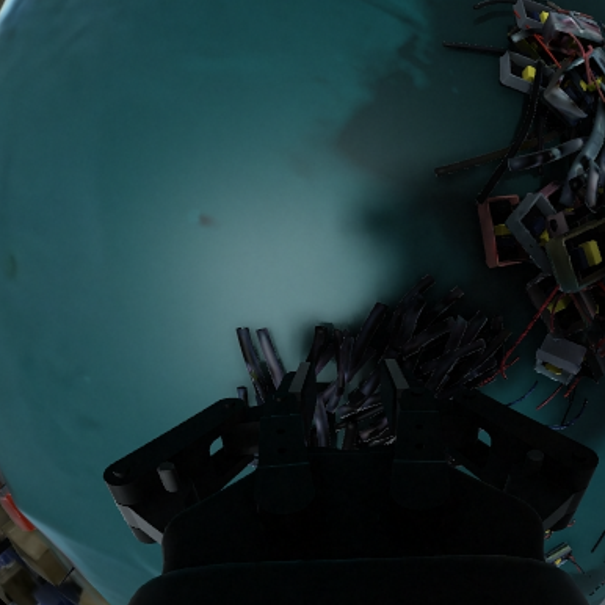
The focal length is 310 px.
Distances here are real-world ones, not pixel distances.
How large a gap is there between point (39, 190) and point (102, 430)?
0.246 meters

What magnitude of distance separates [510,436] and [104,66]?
39.0 cm

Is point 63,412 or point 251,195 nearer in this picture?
point 251,195

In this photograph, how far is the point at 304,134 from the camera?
0.611 feet

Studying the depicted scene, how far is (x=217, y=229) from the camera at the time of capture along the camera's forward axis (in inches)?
8.02

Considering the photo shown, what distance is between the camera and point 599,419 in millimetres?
180

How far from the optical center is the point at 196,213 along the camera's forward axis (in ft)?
0.670

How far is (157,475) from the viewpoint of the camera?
7.0 centimetres

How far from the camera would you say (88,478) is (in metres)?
0.270

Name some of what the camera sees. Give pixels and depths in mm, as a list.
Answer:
- black tubing sleeve (405, 333): 183 mm

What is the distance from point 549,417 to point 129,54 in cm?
49.2

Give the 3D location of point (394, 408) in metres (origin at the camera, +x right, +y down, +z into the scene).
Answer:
(0.035, 0.042, 0.114)

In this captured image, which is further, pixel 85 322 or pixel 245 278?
pixel 85 322

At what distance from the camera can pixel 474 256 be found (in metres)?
0.182

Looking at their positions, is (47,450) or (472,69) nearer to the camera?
(472,69)

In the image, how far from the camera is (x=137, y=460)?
2.86 inches

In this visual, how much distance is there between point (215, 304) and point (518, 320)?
0.703ft

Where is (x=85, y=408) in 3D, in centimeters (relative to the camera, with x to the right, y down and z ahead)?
(-22.0, 10.5, 24.9)
